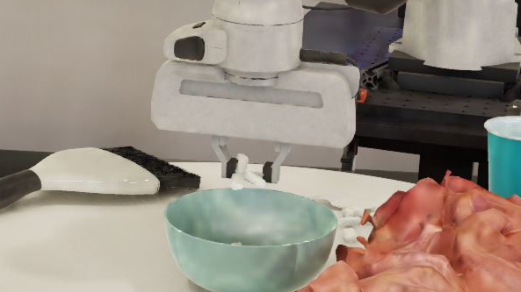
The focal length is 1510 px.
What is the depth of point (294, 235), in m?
1.554
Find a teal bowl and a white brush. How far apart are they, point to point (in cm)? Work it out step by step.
Teal bowl: at (225, 218), depth ≈ 156.4 cm
White brush: at (119, 173), depth ≈ 170.7 cm
Offset in the image plane ≈ 13.2 cm
Depth offset = 170.7 - 156.4 = 14.3 cm
Total distance = sqrt(offset in the image plane^2 + depth offset^2) = sqrt(13.2^2 + 14.3^2) = 19.5 cm
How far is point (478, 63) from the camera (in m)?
1.985
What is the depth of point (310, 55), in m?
1.453
